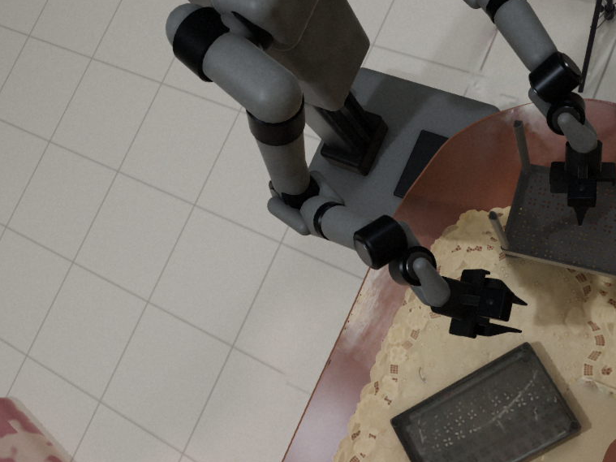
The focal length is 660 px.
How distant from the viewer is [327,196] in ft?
3.781

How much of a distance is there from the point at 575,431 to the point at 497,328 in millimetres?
268

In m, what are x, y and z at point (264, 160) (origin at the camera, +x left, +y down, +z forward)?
(0.070, -0.115, 1.090)

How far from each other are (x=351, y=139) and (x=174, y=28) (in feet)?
2.429

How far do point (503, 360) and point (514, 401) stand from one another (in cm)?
7.3

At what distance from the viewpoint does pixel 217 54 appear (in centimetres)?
96.5

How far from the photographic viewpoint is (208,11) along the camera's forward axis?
3.258 ft

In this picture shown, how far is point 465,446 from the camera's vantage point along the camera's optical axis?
1152mm

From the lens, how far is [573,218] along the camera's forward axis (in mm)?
1141

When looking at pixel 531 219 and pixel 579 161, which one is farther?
pixel 531 219

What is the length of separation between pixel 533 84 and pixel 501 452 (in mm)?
621

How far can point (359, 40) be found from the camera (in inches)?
49.97

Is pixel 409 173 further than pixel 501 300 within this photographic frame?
Yes

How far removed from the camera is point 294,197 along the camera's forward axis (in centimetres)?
115.2

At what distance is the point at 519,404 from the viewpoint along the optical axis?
1134mm

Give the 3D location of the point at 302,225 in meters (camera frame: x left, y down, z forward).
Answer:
(0.009, -0.010, 1.126)

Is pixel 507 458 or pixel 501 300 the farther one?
pixel 507 458
